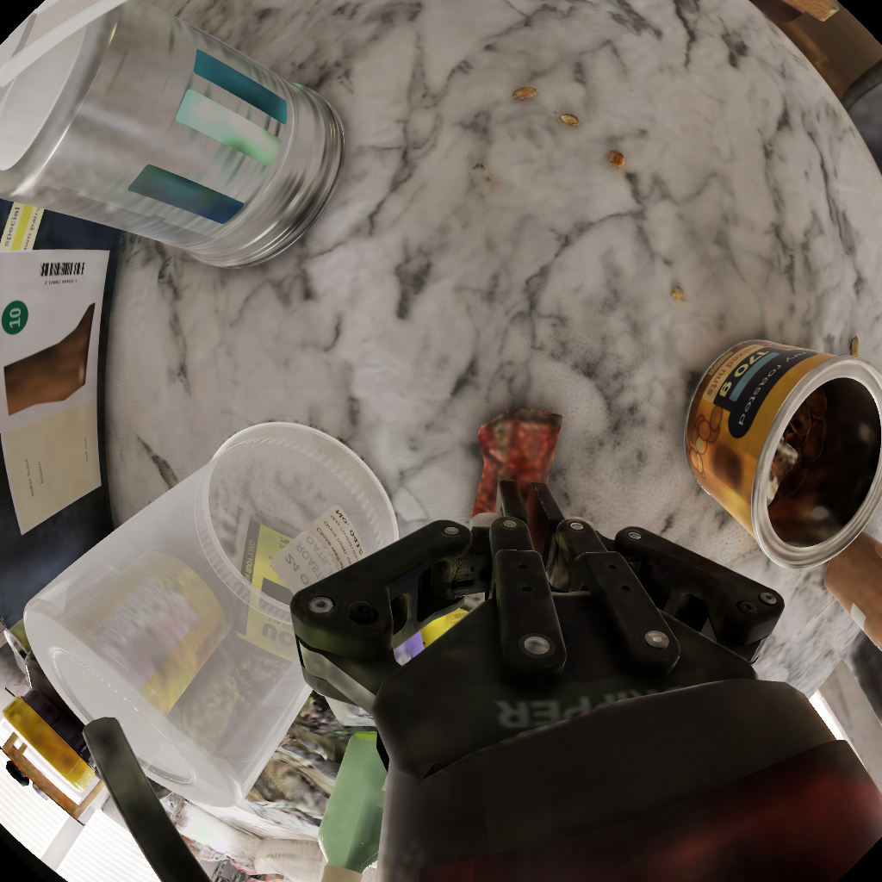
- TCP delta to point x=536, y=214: right: 6 mm, up: 120 mm, forward: 15 mm
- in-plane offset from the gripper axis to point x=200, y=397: left: 161 mm, up: 41 mm
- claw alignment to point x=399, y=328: left: 51 mm, up: 70 mm
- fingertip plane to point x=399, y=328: 20 mm
